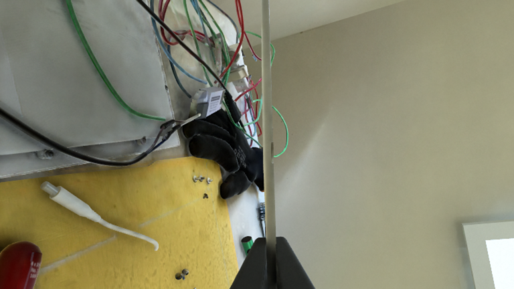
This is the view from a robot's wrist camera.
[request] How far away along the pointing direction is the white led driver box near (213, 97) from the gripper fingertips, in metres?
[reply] about 0.290 metres
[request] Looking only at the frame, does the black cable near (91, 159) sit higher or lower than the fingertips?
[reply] higher
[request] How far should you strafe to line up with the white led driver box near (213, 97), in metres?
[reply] 0.061 metres left
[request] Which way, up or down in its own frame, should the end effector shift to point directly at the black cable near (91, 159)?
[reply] down
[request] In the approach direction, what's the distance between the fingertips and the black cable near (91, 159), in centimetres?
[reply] about 11.8 centimetres
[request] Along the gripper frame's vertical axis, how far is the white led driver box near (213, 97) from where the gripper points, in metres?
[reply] 0.043 metres down
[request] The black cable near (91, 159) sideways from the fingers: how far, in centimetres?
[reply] 12.3 centimetres left
